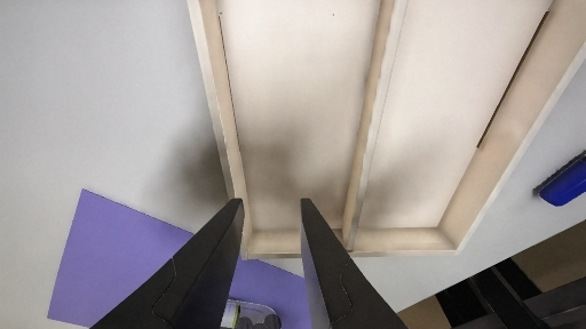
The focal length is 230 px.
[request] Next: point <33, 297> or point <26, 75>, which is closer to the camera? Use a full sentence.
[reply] Comparing point <33, 297> and point <26, 75>, the smaller distance from the camera belongs to point <26, 75>.
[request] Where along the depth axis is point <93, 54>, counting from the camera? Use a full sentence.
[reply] The z-distance from the camera to point <93, 54> is 12.9 centimetres.
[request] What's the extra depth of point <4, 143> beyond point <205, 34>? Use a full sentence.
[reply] Along the optical axis, point <4, 143> is offset behind point <205, 34> by 5.8 centimetres.
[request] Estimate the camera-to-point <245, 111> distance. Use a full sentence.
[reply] From the lens, point <245, 111> is about 14.7 centimetres away.
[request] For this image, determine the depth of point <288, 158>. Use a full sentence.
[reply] In camera coordinates, point <288, 158> has a depth of 16.7 centimetres.
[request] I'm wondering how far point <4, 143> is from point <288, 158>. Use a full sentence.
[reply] The straight-line distance between point <288, 158> and point <4, 143> is 19.7 centimetres.
